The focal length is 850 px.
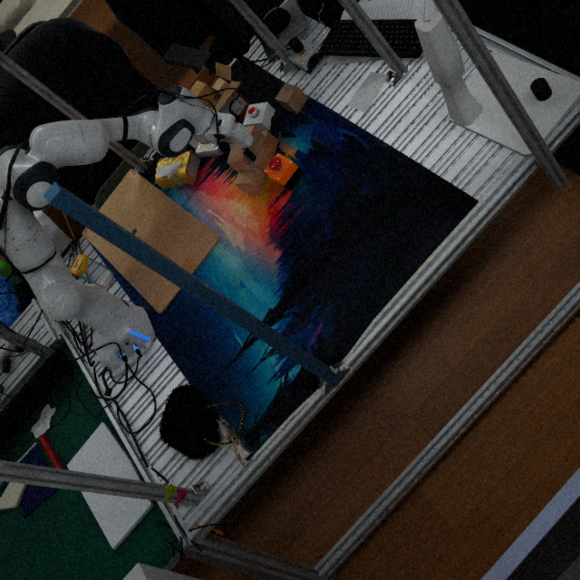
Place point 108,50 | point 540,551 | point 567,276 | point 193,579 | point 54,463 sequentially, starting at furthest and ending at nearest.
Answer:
point 108,50, point 567,276, point 54,463, point 193,579, point 540,551

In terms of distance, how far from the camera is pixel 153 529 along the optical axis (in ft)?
7.284

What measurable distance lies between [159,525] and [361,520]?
2.081 ft

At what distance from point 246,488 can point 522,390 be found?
100.0 cm

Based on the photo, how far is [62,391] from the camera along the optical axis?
8.737 feet

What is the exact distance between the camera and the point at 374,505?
99.15 inches

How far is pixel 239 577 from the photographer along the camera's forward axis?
9.563 ft

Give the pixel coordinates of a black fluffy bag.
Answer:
(180,422)

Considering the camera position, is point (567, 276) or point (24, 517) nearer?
point (24, 517)

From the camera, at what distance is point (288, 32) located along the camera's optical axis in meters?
2.679

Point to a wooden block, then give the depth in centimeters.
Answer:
[246,185], 244.3 centimeters

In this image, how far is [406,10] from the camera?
7.995 feet

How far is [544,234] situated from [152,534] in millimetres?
1569

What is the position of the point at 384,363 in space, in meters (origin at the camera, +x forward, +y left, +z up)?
(2.951, -0.328, -0.256)

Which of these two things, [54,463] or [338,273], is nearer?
[338,273]

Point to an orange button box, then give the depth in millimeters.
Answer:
(288, 169), 2359 millimeters

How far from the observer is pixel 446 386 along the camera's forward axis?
278.0cm

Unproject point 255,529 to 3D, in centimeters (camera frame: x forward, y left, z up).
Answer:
(296.2, 12.1, -83.3)

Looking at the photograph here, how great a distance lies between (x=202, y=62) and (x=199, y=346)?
1.240 meters

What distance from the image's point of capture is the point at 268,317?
2244mm
